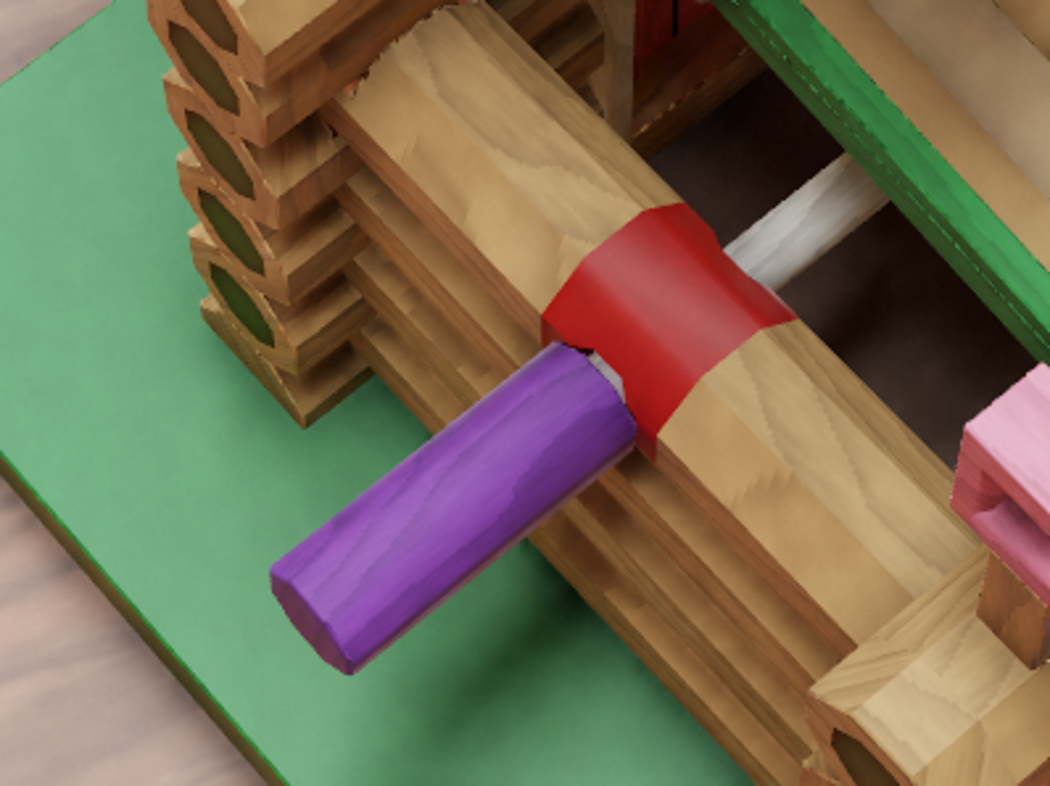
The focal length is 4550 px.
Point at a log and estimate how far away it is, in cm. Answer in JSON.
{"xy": [449, 106], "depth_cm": 48.3}
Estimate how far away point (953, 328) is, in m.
0.553
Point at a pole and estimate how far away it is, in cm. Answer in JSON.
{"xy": [381, 536], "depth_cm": 46.3}
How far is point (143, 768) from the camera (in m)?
0.544
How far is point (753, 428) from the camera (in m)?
0.462
